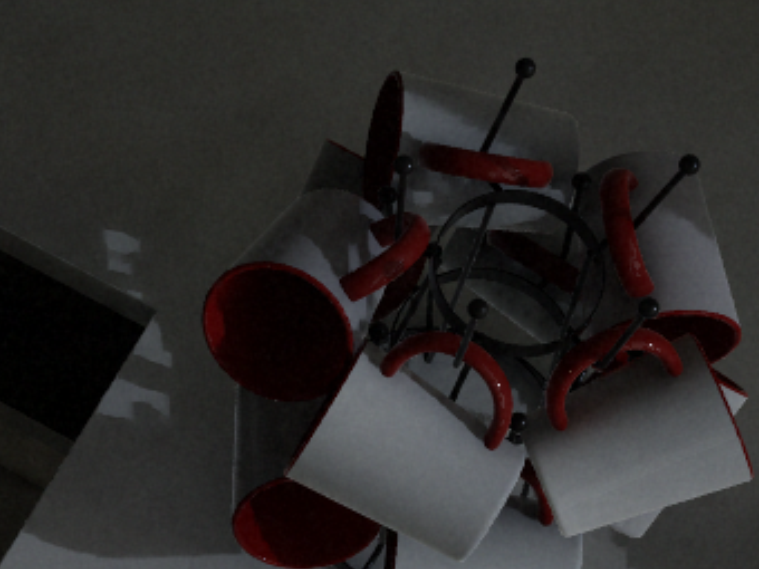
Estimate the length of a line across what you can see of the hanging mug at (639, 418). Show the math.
Actual size ≈ 11.1 cm
Endpoints: (529, 455), (723, 390)
Apparent size = √((723 - 529)² + (455 - 390)²) = 205 px
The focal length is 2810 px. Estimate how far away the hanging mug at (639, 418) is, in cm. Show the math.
Distance from the camera = focal length × actual size / apparent size = 2810 × 11.1 / 205 = 152.2 cm
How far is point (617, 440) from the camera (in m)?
1.543
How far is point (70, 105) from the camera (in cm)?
193.5
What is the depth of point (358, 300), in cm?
154.7
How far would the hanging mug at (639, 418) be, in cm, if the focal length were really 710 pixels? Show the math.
Distance from the camera = focal length × actual size / apparent size = 710 × 11.1 / 205 = 38.4 cm
